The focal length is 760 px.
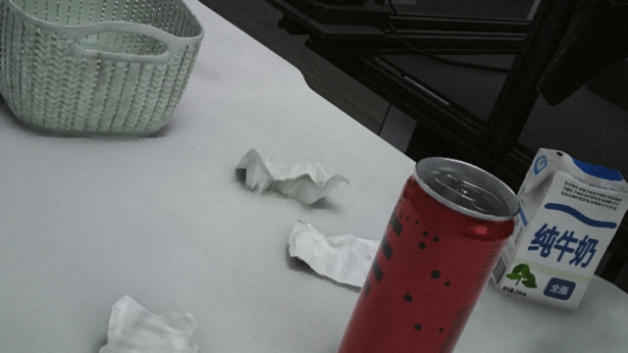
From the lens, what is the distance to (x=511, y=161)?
86.9 cm

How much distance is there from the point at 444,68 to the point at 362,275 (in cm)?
61.5

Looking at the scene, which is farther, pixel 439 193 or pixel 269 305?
pixel 269 305

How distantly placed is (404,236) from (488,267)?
0.042 meters

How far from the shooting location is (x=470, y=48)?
119.6 centimetres

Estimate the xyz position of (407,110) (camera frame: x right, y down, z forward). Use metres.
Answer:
(0.120, -0.085, 0.971)

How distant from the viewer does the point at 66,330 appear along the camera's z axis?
0.407m

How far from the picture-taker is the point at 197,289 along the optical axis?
0.470 metres

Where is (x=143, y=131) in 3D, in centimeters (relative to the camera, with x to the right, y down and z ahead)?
(-13.9, -3.6, 61.7)

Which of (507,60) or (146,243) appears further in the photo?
(507,60)

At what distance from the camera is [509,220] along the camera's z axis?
35.0 centimetres

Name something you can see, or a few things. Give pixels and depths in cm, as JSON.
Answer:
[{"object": "white folded tissue", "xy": [340, 262], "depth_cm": 52.8}, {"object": "white crumpled tissue", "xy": [307, 189], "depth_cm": 59.8}, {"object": "red soda can", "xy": [455, 246], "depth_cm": 34.4}]

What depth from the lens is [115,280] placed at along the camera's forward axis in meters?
0.454

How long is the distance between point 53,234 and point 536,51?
546mm

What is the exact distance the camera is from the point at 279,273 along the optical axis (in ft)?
1.678

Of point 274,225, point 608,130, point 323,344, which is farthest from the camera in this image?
point 608,130

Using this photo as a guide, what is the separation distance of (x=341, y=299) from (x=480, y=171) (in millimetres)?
164

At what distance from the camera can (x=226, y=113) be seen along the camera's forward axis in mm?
710
